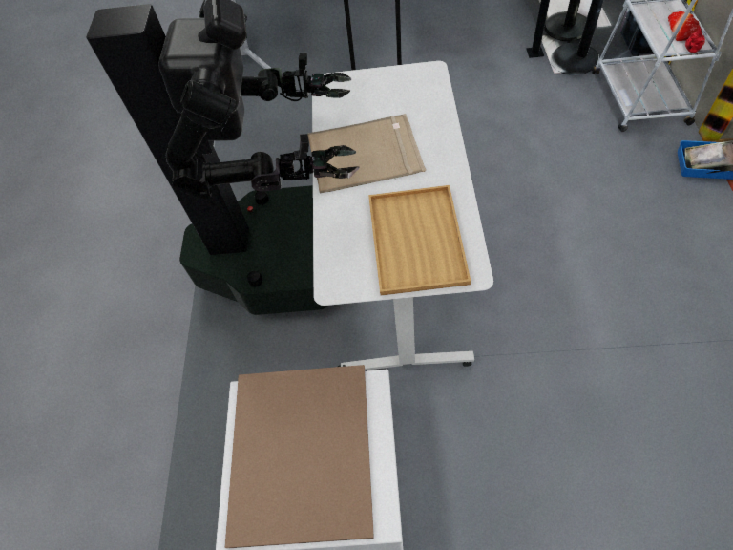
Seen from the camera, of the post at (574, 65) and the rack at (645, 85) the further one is the post.
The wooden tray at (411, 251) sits 6.3 feet from the camera.
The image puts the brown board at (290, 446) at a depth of 6.2 feet.
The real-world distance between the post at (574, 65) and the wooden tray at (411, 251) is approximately 7.8 feet.
